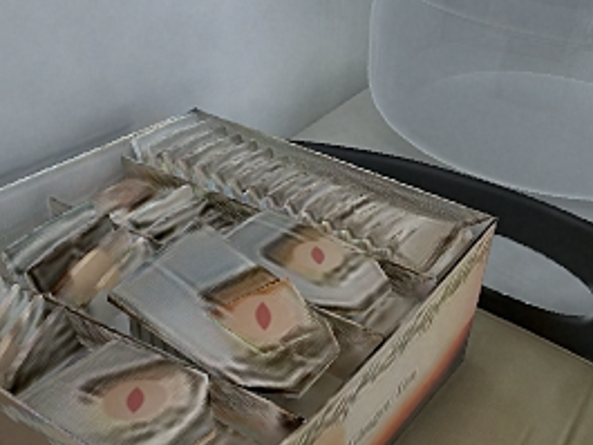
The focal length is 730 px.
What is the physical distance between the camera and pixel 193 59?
37.5cm

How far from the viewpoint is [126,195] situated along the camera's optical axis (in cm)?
29.3

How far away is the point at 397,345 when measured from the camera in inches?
8.61

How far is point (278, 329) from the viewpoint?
0.681 feet

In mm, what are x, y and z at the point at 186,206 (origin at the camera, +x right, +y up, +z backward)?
(-41, 5, -278)

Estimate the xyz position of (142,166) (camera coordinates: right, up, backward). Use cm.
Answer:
(-6.2, 2.1, -30.1)

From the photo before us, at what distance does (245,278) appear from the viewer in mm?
223

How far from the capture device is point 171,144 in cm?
30.8

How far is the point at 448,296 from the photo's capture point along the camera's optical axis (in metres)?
0.25

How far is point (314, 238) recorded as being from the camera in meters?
0.26
